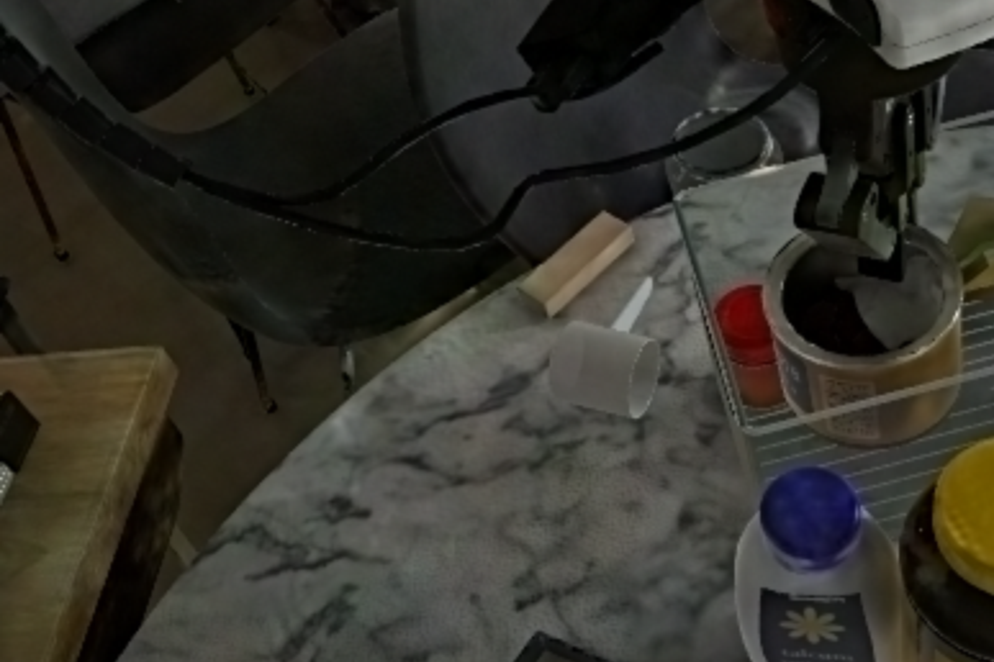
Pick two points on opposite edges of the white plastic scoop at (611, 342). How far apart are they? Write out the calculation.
True span ≈ 5.8 cm
Endpoints: (560, 334), (659, 351)
Span in the image = √((659 − 560)² + (351 − 334)²) = 100 px
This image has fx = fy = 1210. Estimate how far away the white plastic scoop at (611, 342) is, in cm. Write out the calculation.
Distance from the camera = focal length × true span ÷ span in the image = 1210 × 5.8 ÷ 100 = 70.2 cm
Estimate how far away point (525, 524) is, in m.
0.637
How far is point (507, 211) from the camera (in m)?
0.396
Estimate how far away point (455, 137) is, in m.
0.938
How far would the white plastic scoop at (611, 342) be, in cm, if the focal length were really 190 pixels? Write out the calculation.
Distance from the camera = focal length × true span ÷ span in the image = 190 × 5.8 ÷ 100 = 11.0 cm
